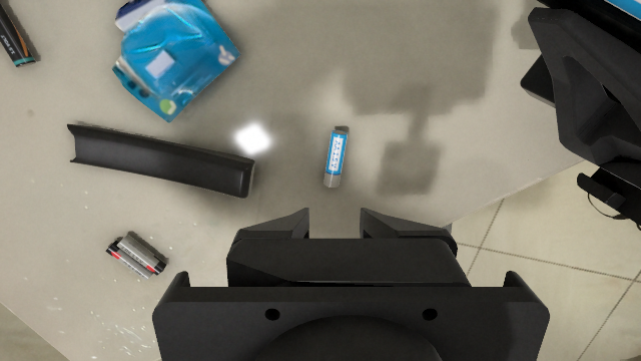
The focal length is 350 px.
Q: What's the depth of the black battery cover located at [176, 159] in this frame? Tell me briefly.
A: I'd estimate 306 mm.
Q: What's the depth of the blue battery located at [337, 147] in this frame? Tell me briefly.
A: I'd estimate 297 mm.
Q: What's the depth of the blue packet located at [156, 75] in this frame? Tell me briefly.
A: I'd estimate 274 mm.
Q: What's the depth of the gray battery located at [132, 245] in this frame? Tell me briefly.
A: I'd estimate 343 mm.
Q: What's the depth of the point at [611, 349] in this frame? Tell me briefly.
A: I'd estimate 1484 mm.
Q: What's the depth of the point at [10, 197] in this frame? Tell me briefly.
A: I'd estimate 338 mm.
